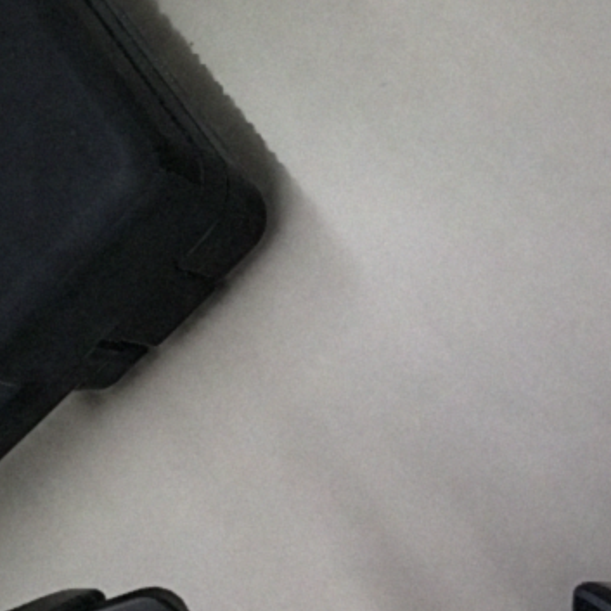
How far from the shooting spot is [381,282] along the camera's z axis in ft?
0.769

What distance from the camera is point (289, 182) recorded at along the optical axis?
254 mm

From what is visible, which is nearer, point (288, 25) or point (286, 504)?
point (286, 504)

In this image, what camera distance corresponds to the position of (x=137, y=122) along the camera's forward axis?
0.211 m

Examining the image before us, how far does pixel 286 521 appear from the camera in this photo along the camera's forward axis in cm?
23.5

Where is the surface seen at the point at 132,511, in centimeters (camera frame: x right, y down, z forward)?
(-5.1, 6.1, 26.0)

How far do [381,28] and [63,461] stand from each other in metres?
0.163

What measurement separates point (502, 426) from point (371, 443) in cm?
3.5

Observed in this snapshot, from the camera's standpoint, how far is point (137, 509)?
259 millimetres

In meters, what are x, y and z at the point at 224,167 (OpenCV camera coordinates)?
(-0.021, -0.036, 0.229)

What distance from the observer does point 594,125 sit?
21.4 centimetres

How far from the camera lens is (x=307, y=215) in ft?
0.818

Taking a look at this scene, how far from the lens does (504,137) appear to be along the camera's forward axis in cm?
22.5

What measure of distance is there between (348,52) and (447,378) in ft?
0.327

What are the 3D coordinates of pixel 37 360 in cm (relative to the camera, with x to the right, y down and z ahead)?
(-7.0, 1.4, 23.0)

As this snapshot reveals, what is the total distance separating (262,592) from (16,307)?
99 mm

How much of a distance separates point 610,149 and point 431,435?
8.3 cm

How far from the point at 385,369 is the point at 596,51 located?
97 mm

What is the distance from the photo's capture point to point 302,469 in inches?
9.28
